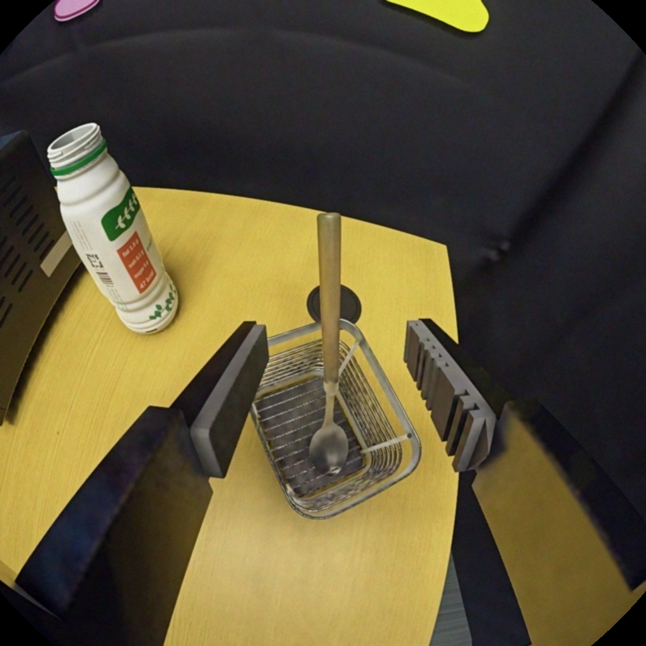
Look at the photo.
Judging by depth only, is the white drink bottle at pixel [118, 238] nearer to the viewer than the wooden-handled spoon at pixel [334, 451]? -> yes
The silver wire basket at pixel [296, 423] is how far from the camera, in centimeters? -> Close to 22.7 centimeters.
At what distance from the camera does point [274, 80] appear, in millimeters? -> Roughly 329 millimeters from the viewpoint.
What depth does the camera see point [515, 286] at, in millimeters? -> It's about 663 millimeters away.
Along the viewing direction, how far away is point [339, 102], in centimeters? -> 36.4 centimeters, roughly.
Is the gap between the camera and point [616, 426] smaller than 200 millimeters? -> no
